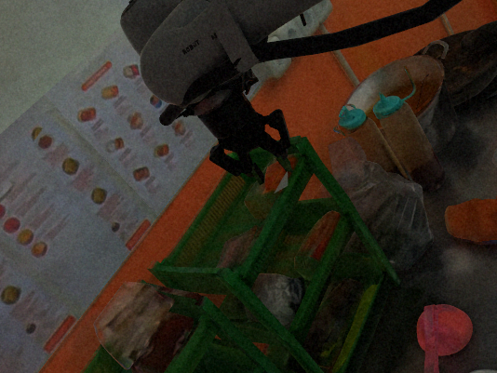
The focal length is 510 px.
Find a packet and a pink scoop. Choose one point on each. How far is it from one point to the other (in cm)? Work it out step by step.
Packet: at (143, 312), depth ≈ 78.3 cm
Pink scoop: at (436, 329), depth ≈ 83.5 cm
Difference across the image ≈ 46.7 cm
Depth difference = 83.5 − 78.3 = 5.2 cm
Total distance = √(difference across the image² + depth difference²) = √(46.7² + 5.2²) = 47.0 cm
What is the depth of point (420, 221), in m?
1.013
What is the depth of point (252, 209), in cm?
86.0
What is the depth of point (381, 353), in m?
0.923
